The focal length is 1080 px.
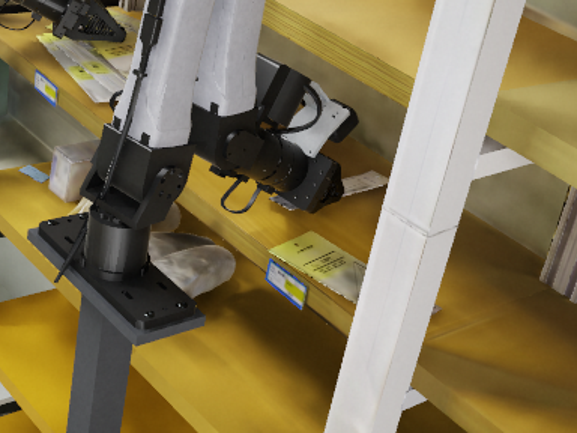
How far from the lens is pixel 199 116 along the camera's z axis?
3.557 ft

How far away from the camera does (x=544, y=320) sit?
1176 millimetres

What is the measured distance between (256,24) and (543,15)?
0.389m

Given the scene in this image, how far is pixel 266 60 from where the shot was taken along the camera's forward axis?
1.140 metres

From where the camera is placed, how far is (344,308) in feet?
3.684

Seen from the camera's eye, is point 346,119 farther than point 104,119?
No

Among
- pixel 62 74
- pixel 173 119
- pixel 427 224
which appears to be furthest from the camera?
pixel 62 74

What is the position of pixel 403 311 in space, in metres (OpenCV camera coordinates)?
(0.106, 0.088, 1.001)

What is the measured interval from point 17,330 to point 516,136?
121.7 cm

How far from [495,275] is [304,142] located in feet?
0.877

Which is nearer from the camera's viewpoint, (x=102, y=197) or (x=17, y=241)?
(x=102, y=197)

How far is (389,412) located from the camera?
1071 millimetres

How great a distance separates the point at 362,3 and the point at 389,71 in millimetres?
184

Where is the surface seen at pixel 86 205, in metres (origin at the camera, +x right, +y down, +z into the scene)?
(-0.311, -0.017, 1.667)

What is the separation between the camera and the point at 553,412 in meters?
1.032

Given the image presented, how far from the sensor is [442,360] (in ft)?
3.516

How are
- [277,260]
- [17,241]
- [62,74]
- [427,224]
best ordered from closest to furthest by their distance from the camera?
[427,224] → [277,260] → [62,74] → [17,241]

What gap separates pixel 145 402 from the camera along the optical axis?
5.900 feet

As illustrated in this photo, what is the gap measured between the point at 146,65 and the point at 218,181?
346mm

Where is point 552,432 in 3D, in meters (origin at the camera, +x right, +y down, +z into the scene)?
(0.245, 0.200, 1.004)

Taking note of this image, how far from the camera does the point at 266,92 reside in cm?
113.3

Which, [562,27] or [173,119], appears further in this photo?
[562,27]

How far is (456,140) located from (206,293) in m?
0.766
